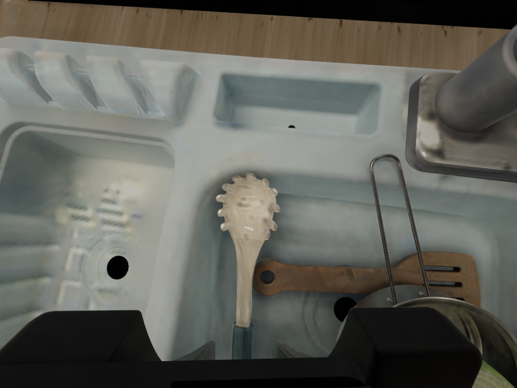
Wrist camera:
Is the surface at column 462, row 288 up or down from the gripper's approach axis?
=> Shift up.
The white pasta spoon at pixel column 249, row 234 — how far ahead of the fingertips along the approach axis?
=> 1.4 inches along the approach axis.
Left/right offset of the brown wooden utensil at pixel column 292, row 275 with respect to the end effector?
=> About 1.4 inches right.
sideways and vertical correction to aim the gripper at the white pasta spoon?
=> That's 0.2 inches right and 2.1 inches up.
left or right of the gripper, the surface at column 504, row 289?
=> The surface at column 504, row 289? right.
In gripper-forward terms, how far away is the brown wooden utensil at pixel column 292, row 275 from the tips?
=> Something like 1.5 inches.
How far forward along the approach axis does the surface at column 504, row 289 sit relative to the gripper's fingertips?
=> The surface at column 504, row 289 is 0.7 inches ahead.
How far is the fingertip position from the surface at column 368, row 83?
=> 6.7 inches, roughly.
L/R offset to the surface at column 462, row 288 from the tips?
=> Close to 5.9 inches right.
